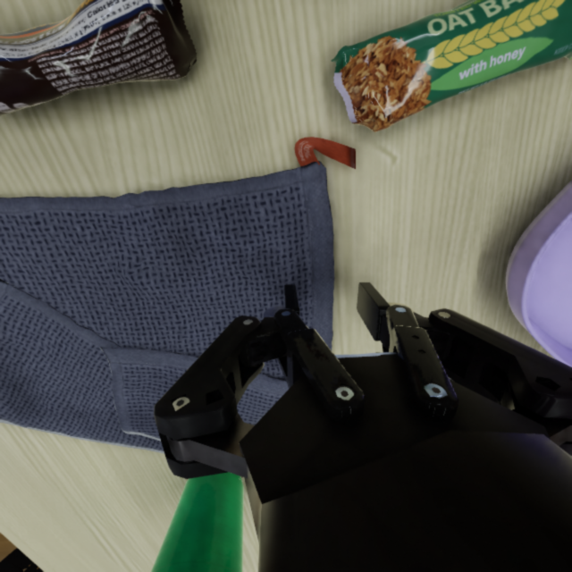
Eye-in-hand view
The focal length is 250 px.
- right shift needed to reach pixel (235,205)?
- nope
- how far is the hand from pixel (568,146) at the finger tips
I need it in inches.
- About 6.8in straight-line.
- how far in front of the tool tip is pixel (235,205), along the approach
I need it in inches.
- Still 0.4in.
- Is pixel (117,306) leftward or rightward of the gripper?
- I'm going with left.
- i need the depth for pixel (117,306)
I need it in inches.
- The camera is 7.1in from pixel (117,306).
